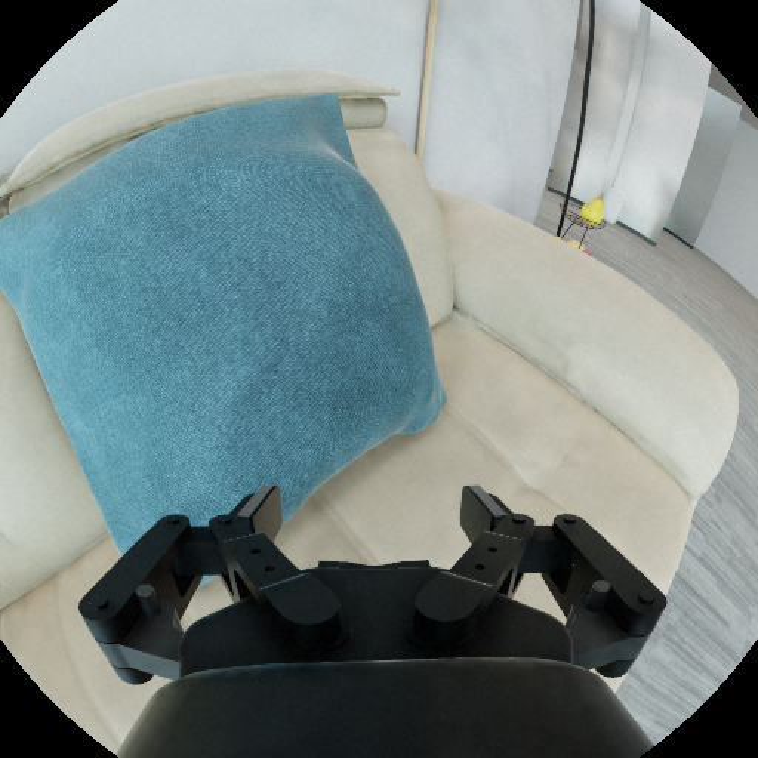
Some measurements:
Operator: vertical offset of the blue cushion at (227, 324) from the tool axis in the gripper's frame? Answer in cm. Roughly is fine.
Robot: 9 cm up
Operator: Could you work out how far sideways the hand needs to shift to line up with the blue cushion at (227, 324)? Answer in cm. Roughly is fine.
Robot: 9 cm left
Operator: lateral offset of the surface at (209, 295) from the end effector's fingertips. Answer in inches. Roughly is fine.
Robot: 4 in left
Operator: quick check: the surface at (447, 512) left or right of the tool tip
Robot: right
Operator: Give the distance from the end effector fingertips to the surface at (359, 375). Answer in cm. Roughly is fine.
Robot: about 10 cm
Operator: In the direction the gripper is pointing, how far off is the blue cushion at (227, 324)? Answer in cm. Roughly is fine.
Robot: about 4 cm
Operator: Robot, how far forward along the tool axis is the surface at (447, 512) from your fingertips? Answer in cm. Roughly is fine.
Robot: about 16 cm
